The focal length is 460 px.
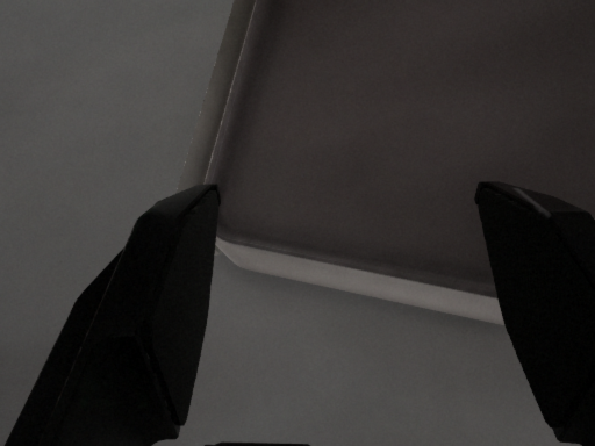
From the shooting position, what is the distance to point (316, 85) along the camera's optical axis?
180mm

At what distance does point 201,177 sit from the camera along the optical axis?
18.1 cm

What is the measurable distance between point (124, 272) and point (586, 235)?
72 millimetres

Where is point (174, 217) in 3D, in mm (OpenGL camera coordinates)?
(-21, 1, -80)

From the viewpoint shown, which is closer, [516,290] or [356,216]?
[516,290]

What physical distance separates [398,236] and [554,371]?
9.1 centimetres

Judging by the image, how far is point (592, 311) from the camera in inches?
2.53

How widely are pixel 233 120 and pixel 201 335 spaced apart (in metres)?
0.102

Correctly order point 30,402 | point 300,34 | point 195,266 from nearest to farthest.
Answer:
point 30,402, point 195,266, point 300,34

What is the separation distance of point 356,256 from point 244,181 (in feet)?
0.162

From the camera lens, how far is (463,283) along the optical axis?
15.2 cm

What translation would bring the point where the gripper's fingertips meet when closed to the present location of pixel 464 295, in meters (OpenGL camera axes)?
(0.047, -0.033, -0.052)

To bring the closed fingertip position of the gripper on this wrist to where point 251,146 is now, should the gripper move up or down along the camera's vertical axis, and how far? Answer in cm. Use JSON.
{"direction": "up", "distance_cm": 2.2}

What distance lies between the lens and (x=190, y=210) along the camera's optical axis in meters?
0.087

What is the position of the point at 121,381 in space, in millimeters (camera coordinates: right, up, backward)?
(-25, -23, -66)

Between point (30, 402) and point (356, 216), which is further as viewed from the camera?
point (356, 216)

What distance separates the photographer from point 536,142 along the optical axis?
6.71 inches

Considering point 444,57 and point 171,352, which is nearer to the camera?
point 171,352

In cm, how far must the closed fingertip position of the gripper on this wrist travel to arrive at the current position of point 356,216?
5.6

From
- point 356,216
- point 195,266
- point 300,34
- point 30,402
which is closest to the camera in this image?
point 30,402

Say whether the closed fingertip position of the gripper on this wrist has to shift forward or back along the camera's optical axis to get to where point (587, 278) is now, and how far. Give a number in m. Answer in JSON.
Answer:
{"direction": "back", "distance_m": 0.044}

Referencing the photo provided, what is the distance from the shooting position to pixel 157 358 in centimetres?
6.5

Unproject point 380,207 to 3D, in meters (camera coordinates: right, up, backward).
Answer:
(0.030, 0.006, -0.166)

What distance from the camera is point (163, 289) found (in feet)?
0.223

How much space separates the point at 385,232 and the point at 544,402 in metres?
0.090

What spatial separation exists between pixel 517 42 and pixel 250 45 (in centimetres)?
10.5

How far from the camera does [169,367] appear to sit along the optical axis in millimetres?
71
